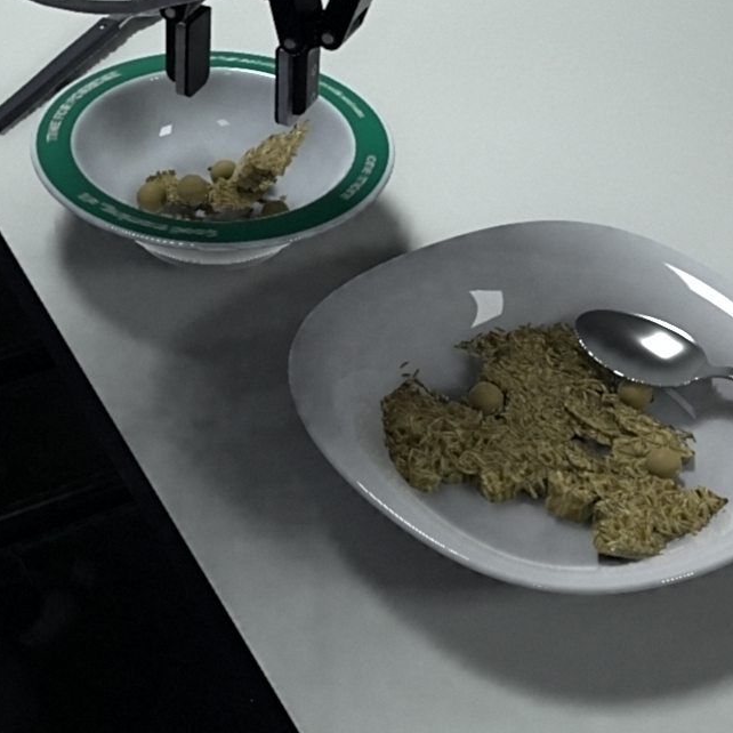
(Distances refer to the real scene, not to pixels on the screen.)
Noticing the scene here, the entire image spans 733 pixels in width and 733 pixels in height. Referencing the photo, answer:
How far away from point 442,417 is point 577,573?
0.116 meters

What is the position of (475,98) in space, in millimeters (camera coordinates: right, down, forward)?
(58, -143, 966)

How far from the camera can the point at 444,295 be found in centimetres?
78.1

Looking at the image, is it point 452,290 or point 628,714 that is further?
point 452,290

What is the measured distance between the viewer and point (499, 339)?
78.5cm

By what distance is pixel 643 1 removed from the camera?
1.063m

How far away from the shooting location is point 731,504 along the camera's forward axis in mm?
716

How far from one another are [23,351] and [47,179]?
94.1 centimetres

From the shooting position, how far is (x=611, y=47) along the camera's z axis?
1.018m

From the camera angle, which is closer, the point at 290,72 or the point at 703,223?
the point at 290,72

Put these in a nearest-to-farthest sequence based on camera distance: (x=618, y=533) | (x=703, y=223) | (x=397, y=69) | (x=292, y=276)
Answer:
1. (x=618, y=533)
2. (x=292, y=276)
3. (x=703, y=223)
4. (x=397, y=69)

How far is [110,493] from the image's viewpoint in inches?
62.33

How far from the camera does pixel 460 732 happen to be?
25.02 inches

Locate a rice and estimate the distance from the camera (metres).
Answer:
[408, 419], 0.740 metres

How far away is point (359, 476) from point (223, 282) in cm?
18.3

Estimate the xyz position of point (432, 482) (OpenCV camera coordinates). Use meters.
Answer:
(0.026, 0.046, 0.718)

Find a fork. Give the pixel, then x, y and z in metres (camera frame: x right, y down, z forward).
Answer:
[66, 61], at (-0.157, -0.160, 0.948)

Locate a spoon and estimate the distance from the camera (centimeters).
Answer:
(628,346), 78.2 centimeters

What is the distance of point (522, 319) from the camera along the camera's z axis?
2.608 feet

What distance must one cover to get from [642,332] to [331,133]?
181mm
